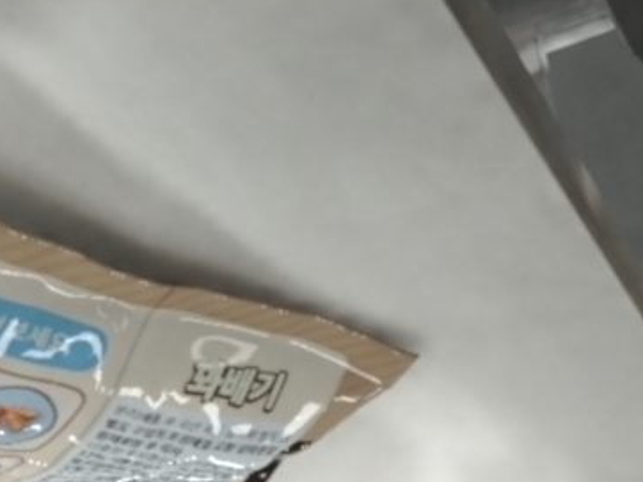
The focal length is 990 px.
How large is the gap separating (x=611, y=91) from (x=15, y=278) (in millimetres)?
1160

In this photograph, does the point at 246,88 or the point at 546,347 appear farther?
the point at 546,347

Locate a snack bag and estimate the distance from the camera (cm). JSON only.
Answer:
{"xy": [135, 406], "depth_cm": 25.6}

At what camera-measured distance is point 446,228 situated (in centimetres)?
24.5

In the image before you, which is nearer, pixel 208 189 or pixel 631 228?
pixel 208 189

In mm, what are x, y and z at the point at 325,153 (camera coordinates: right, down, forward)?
(1, -20, 222)

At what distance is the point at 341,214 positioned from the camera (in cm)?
24.1

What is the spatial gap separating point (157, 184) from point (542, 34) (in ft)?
3.061

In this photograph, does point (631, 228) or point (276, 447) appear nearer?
point (276, 447)

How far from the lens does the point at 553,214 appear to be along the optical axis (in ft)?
0.785

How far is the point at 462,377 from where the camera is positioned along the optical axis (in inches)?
12.14

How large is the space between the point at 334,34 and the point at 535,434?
0.193m

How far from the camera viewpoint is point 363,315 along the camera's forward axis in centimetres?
28.0

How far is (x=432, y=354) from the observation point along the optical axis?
29.7 cm

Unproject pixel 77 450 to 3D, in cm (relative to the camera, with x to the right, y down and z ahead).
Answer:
(-6.4, 5.4, 26.1)

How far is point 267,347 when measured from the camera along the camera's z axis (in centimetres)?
27.2

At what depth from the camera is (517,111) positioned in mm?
214
